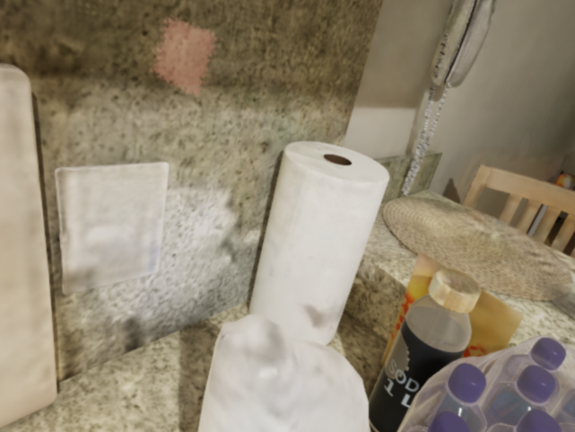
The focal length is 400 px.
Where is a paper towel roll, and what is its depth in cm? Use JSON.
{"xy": [310, 199], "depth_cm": 48.9}
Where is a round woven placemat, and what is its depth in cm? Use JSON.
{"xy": [527, 267], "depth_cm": 74.5}
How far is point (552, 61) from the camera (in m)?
1.442
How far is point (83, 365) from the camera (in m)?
0.480
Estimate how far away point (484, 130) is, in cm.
125.4
